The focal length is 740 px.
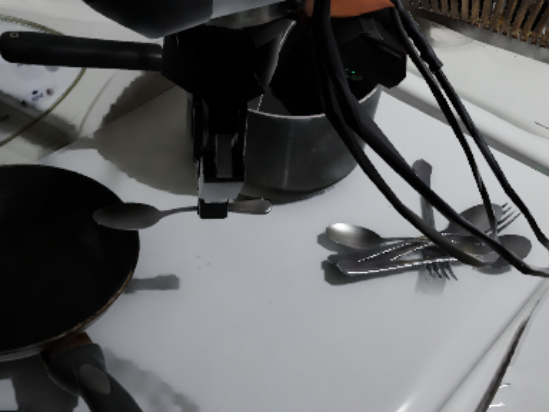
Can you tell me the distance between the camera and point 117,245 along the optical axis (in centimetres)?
62.2

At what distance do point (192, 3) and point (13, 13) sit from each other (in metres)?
0.477

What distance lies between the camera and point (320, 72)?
0.233m

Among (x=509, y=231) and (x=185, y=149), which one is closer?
(x=509, y=231)

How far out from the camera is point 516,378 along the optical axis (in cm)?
60.5

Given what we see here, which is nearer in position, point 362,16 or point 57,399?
point 362,16

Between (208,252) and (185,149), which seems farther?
(185,149)

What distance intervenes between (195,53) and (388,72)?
4.38 inches

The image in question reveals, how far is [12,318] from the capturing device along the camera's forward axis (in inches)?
22.45

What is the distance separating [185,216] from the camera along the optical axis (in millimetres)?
671

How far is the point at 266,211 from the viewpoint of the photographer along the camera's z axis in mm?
558

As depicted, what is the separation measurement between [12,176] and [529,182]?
1.632 feet

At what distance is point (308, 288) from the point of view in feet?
2.041

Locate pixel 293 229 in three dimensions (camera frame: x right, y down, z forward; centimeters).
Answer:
(1.7, 2.1, 67.1)

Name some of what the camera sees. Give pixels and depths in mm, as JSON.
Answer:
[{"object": "spoon", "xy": [115, 212], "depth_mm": 550}, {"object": "silver utensil", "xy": [412, 249], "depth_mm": 654}]

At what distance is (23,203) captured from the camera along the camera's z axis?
0.653 meters

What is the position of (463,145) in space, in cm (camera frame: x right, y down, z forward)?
(10.6, -3.4, 41.6)

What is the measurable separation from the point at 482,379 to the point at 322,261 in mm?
163
